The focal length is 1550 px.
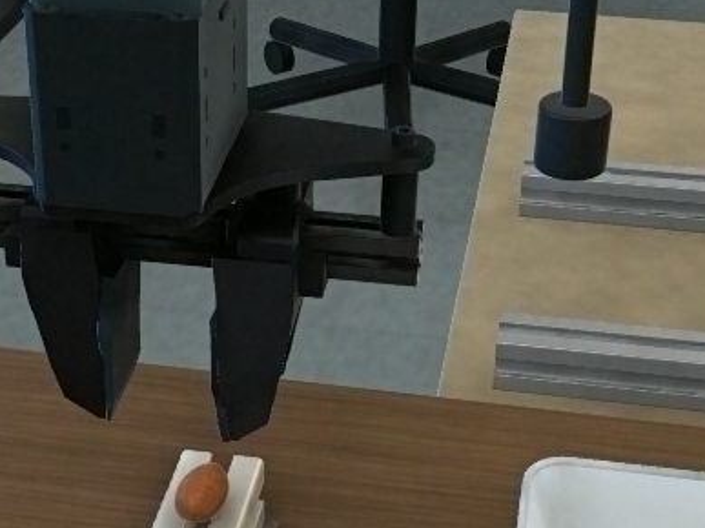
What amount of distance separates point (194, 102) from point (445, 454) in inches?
6.83

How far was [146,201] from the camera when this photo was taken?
10.32 inches

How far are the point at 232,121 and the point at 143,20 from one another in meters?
0.042

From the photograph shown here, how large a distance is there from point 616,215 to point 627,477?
1.163 ft

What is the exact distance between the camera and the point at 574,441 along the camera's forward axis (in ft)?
1.338

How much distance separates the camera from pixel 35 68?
0.831ft

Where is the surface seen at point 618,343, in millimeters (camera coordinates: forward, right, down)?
(571, 98, 29)

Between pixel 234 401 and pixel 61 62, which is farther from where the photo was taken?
pixel 234 401

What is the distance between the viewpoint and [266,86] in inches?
88.18

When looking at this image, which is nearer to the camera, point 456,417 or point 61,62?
point 61,62

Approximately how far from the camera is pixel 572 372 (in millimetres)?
569

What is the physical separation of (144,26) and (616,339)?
0.355 meters

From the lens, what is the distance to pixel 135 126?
25.6 cm

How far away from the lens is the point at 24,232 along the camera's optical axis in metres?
0.294

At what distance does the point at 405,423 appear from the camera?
0.413m

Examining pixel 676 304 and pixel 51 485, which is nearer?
pixel 51 485

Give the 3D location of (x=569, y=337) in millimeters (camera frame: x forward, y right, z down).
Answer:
(573, 80, 27)

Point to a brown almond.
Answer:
(210, 483)
